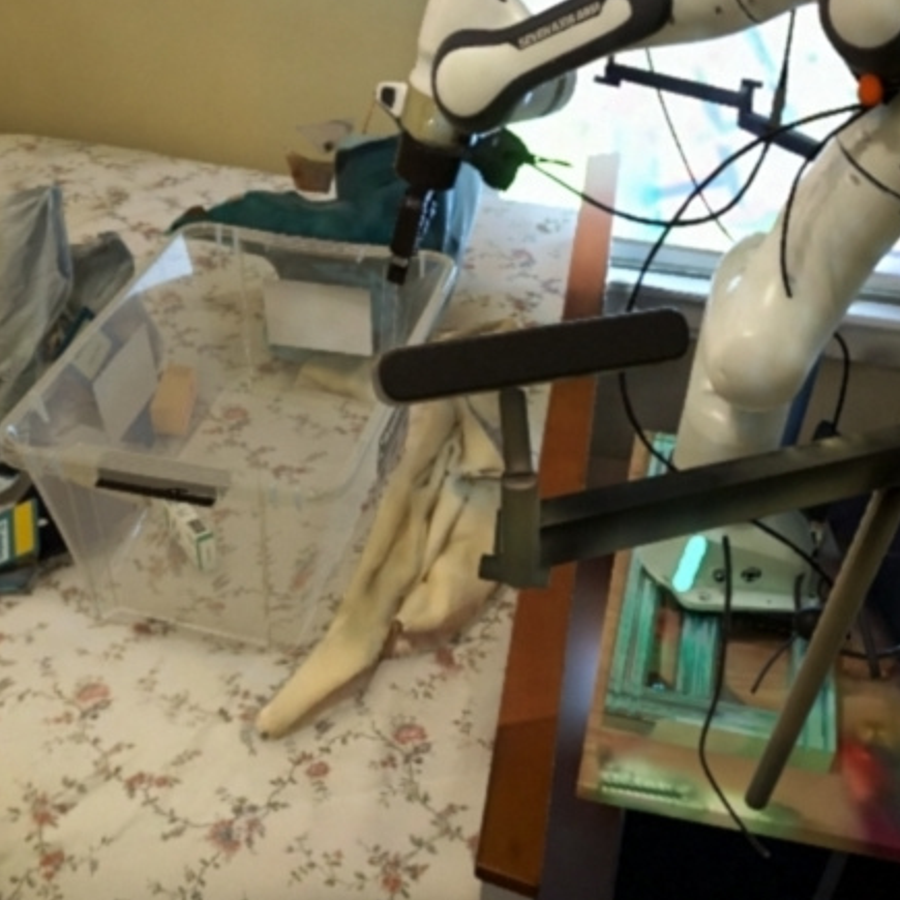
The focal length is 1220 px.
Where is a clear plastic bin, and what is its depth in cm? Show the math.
Location: (121, 390)
Edges: (51, 367), (390, 471)
Size in pixels = sqrt((390 - 51)^2 + (471 - 367)^2) = 355 px
Actual size: about 40.3 cm
Depth = focal length * actual size / size in pixels = 1220 * 40.3 / 355 = 138.5 cm
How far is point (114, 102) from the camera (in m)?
2.527
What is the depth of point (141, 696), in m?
1.357
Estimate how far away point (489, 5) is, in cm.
126.5
